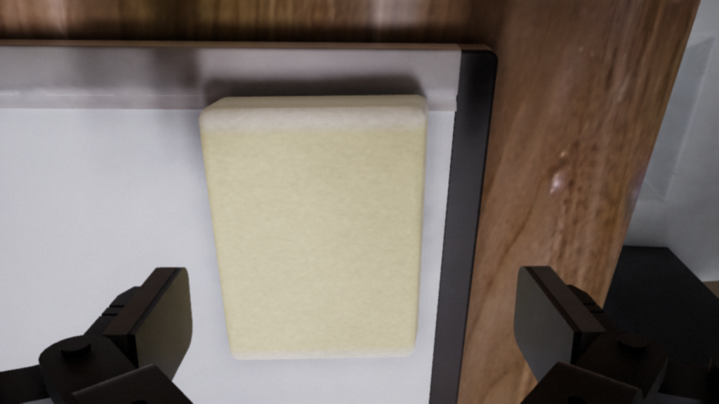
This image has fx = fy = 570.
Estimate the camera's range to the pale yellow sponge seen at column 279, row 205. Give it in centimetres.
The depth is 19.2 cm.
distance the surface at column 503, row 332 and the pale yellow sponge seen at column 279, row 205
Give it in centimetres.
The distance is about 12.5 cm.
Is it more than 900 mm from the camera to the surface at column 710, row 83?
No
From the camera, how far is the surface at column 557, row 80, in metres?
0.206 m from the camera.
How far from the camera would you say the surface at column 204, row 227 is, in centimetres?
Somewhere near 21.6 cm.
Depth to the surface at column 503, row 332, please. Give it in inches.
Its depth is about 10.1 in.
